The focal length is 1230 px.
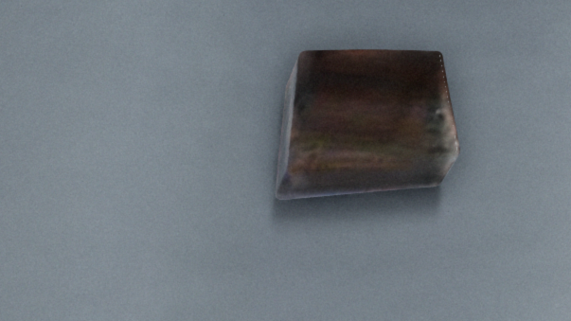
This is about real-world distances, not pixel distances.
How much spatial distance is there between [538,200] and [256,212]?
0.09 m

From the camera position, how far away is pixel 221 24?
40.9cm

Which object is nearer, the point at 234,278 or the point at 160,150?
the point at 234,278

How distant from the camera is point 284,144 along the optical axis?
1.226ft

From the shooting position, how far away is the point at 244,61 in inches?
15.78

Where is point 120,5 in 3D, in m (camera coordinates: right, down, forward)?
(-0.056, -0.052, 0.416)

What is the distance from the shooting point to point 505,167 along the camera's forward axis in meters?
0.38

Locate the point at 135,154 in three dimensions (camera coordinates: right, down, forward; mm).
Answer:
(-47, -2, 384)

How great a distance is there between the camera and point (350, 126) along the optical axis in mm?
365

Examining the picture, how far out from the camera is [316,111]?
0.37 m

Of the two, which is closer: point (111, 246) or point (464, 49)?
point (111, 246)

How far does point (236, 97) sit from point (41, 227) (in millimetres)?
74

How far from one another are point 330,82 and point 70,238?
9.1cm

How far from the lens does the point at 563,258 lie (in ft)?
1.17

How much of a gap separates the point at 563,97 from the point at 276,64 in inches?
3.62

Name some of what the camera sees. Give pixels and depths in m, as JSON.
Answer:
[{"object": "small brown block", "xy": [363, 104], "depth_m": 0.368}]

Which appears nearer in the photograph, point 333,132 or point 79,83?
point 333,132

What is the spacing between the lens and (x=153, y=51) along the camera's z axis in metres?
0.41
